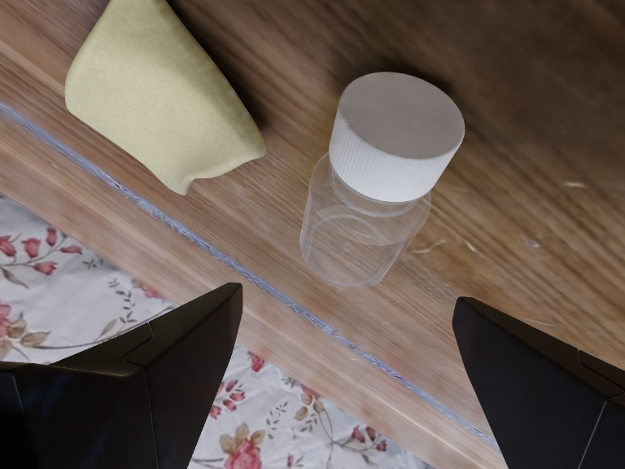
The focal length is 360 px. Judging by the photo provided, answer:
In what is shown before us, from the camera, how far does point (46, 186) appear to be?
14.56 inches

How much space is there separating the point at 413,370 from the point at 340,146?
278 mm

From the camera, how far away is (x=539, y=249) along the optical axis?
0.152 m

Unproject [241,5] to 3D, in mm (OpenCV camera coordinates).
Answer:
(-25, -79, 125)

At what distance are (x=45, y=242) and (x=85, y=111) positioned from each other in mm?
388

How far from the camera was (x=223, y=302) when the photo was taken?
90 mm

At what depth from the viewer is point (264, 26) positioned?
0.418ft

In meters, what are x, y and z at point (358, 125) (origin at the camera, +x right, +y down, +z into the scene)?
(0.013, -0.030, 0.098)

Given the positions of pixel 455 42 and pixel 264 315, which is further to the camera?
pixel 264 315

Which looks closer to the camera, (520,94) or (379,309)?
(520,94)

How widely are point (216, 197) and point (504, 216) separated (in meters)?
0.168

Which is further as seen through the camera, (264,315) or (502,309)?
(264,315)

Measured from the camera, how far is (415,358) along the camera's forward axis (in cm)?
30.2

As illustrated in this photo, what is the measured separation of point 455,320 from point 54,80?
249 mm

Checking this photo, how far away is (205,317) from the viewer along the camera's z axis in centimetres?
8.1

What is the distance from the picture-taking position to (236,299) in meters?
0.101

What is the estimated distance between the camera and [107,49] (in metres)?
0.145
